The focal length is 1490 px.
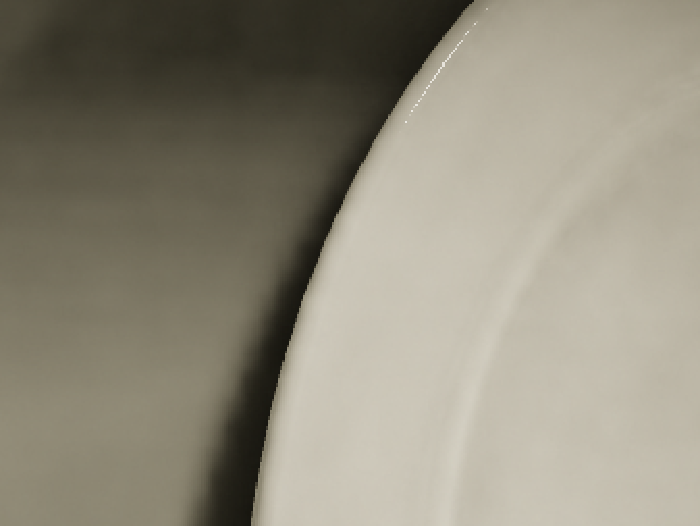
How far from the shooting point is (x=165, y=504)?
0.171 m

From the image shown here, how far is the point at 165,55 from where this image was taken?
0.167 metres

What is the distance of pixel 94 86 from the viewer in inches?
6.41

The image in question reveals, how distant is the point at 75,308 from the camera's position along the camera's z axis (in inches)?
6.42

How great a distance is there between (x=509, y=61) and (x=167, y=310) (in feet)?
0.157

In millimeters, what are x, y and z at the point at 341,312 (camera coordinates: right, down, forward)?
(-1, 5, 158)

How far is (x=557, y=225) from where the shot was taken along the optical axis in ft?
0.618

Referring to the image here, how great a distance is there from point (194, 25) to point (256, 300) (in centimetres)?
3.2

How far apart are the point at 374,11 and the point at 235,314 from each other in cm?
4.1

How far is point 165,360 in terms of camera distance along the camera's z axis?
169 millimetres

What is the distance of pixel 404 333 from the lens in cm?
16.6

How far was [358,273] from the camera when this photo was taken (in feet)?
0.520

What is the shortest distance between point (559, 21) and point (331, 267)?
0.139 feet

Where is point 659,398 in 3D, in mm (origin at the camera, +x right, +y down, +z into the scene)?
(43, 19, 207)

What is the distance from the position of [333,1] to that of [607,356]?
61mm

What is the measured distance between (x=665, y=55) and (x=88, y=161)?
74mm

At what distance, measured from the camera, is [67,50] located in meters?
0.161

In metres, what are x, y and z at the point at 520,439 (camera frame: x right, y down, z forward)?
(0.022, 0.023, 0.192)
